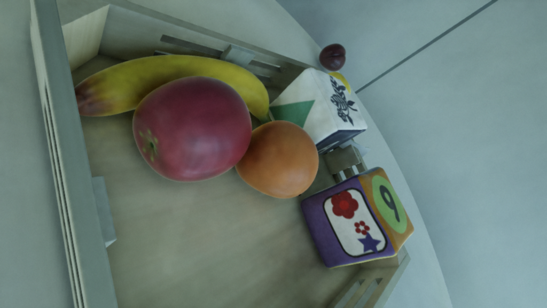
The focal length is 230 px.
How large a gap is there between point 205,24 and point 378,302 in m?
0.358

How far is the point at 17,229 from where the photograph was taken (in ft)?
0.393

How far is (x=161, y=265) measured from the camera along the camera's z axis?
15.1cm

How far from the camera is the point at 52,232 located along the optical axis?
0.420 feet

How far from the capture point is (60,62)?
0.382 ft

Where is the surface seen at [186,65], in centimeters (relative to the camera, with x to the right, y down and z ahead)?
(-7.0, -7.1, 18.6)

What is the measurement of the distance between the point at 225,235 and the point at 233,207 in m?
0.025

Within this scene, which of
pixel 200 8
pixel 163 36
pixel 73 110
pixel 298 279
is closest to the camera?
pixel 73 110

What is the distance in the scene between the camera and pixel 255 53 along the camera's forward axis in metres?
0.248

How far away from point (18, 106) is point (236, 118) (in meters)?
0.131

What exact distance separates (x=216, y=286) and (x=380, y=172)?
199 mm

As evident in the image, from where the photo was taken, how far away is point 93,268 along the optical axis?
0.306 feet

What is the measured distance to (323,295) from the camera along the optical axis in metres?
0.231

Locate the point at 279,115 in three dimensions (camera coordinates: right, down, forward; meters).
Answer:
(0.007, -0.047, 0.279)

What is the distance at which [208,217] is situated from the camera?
18.5cm

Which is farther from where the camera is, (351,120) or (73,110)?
(351,120)
